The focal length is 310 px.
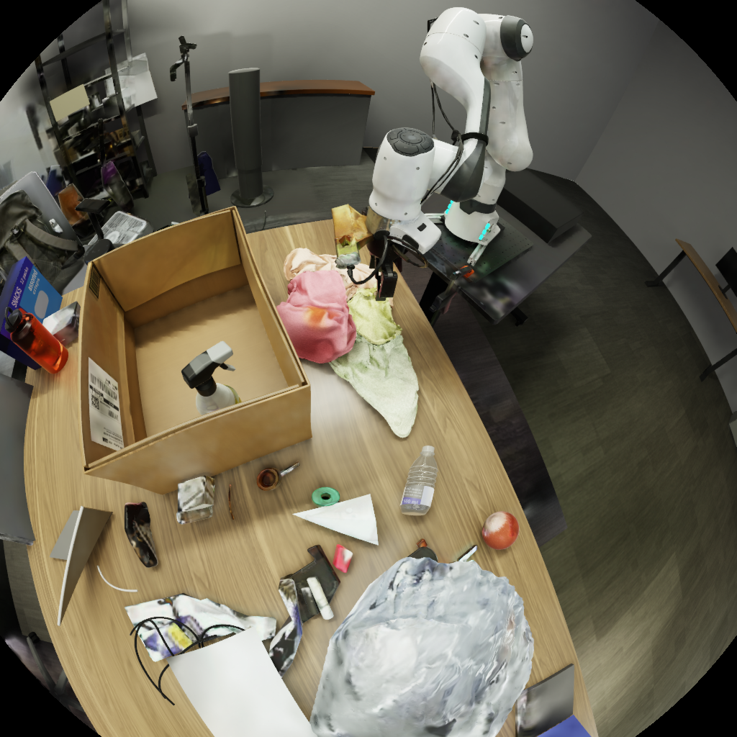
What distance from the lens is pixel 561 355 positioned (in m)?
1.780

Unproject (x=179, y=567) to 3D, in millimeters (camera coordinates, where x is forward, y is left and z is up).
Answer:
(459, 379, -399)

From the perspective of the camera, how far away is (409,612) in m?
0.346

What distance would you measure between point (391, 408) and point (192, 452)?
399mm

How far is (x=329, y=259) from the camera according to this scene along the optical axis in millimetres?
851

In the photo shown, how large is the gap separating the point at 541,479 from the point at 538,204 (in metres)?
1.310

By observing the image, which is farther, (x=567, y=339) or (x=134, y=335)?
(x=567, y=339)

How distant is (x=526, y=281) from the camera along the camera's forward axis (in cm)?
92.5

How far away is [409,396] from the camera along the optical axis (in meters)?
0.681

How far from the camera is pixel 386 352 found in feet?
2.390

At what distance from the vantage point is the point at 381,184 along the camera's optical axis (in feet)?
1.334

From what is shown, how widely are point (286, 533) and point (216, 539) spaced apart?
0.476 ft

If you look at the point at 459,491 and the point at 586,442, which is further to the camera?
the point at 586,442

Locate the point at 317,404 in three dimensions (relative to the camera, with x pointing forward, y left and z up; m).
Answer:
(0.675, 0.112, -0.079)

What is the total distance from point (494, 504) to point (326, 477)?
0.378 metres

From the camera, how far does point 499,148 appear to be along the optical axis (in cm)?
59.0

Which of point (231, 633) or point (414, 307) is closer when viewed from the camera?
point (231, 633)
